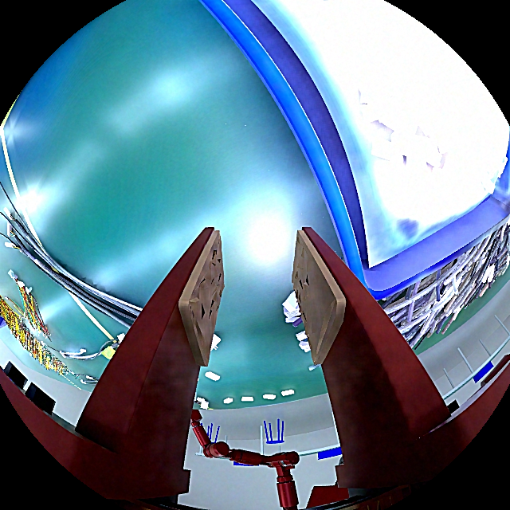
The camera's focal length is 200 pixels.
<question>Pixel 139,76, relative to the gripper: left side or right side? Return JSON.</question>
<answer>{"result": "left"}</answer>
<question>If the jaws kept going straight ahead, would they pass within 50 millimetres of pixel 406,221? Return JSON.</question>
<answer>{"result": false}</answer>
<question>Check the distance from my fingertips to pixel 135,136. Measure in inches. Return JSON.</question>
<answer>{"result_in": 5.1}</answer>
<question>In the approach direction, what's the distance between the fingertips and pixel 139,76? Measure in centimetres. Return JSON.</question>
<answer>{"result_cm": 7.0}</answer>
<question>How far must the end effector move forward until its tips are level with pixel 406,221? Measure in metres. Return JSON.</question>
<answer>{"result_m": 0.048}</answer>
